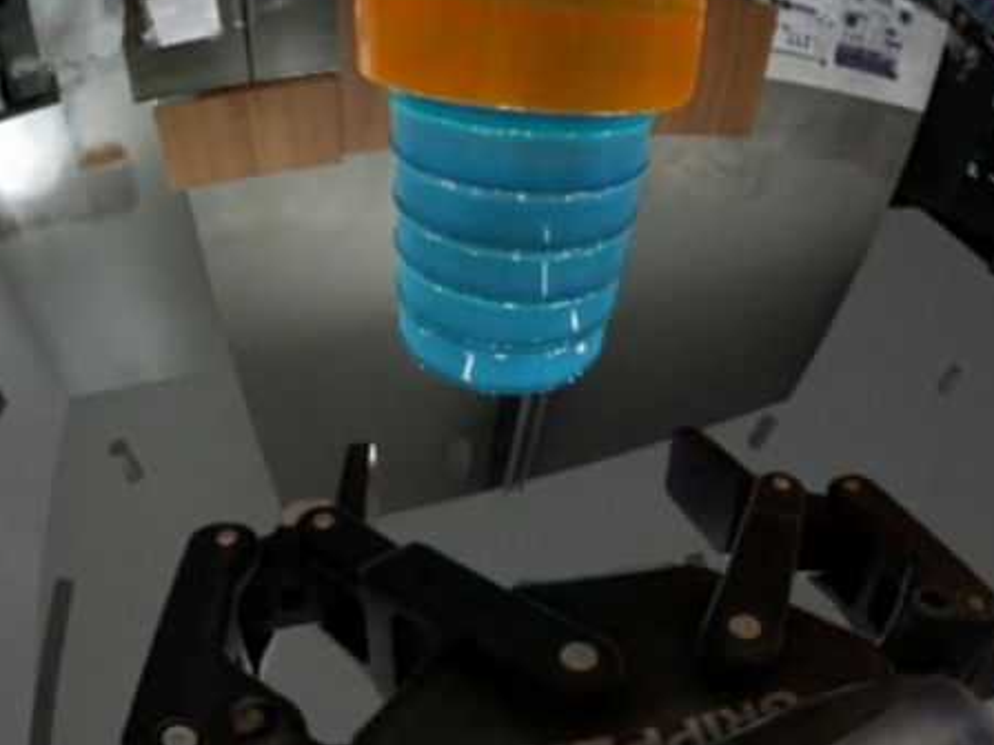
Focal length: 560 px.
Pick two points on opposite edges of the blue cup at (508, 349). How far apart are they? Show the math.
Real size ≈ 6.4 cm
Endpoints: (397, 328), (589, 365)
Apparent size = √((589 − 397)² + (365 − 328)²) = 196 px
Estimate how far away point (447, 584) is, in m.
0.08
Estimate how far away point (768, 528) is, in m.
0.08
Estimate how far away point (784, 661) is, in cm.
6.1
